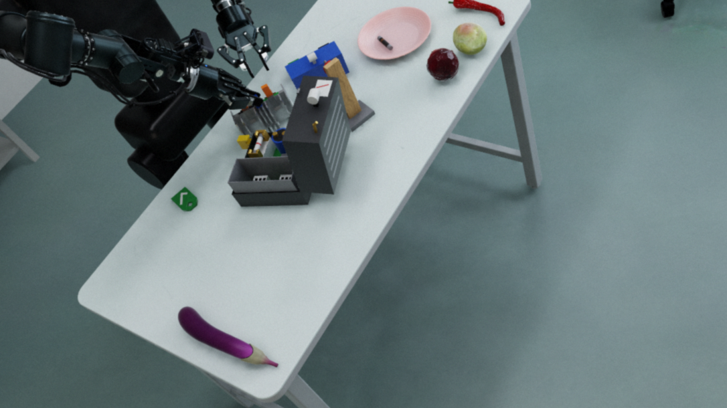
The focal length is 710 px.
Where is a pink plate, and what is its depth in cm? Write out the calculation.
Position in the image: (410, 35)
Edges: (358, 45), (431, 20)
Apparent size = √((431 − 358)² + (45 − 20)²) = 77 px
Actual size ≈ 19.4 cm
Distance = focal length × actual size / apparent size = 710 × 19.4 / 77 = 178.9 cm
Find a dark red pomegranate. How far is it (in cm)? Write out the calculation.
Position in the image: (436, 62)
Edges: (437, 79), (448, 48)
Apparent size = √((448 − 437)² + (79 − 48)²) = 33 px
Actual size ≈ 7.4 cm
Distance = focal length × actual size / apparent size = 710 × 7.4 / 33 = 159.2 cm
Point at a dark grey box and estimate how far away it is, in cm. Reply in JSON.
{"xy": [308, 150], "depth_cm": 141.0}
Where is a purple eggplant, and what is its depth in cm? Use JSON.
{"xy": [211, 335], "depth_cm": 138.7}
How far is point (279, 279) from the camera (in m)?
1.482
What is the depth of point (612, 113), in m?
2.459
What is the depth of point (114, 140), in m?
3.069
